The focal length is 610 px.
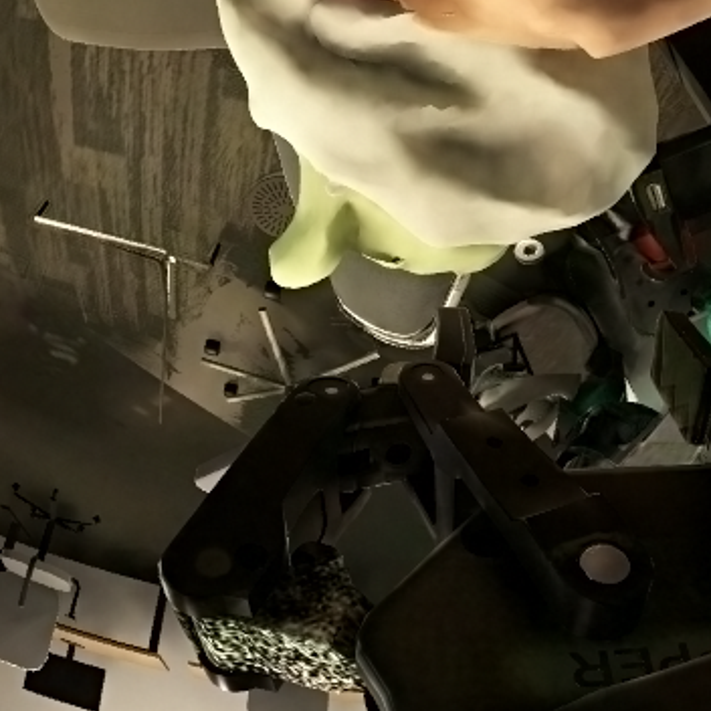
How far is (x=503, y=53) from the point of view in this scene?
183 mm

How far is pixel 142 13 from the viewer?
65.9 cm

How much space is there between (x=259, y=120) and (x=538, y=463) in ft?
0.79

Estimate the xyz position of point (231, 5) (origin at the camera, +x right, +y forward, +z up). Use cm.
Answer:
(-5.8, 22.6, 14.5)

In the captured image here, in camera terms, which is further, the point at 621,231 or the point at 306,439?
the point at 621,231

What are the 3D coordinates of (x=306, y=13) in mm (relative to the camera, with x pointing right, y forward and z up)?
(-24, 213, 132)

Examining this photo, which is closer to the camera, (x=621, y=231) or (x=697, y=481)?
(x=697, y=481)

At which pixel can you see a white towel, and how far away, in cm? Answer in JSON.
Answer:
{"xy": [384, 126], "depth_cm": 21.1}

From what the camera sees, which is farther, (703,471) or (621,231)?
(621,231)

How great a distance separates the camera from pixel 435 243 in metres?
0.25

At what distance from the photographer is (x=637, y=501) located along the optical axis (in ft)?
0.28

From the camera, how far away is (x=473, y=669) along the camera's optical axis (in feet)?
0.21

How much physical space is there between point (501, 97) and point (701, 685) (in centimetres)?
20.4

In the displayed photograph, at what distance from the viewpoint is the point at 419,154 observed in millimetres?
215

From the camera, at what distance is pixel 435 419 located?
0.338 ft

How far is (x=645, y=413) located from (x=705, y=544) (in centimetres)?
25.5

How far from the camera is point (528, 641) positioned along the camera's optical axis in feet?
0.22

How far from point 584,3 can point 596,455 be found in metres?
0.25
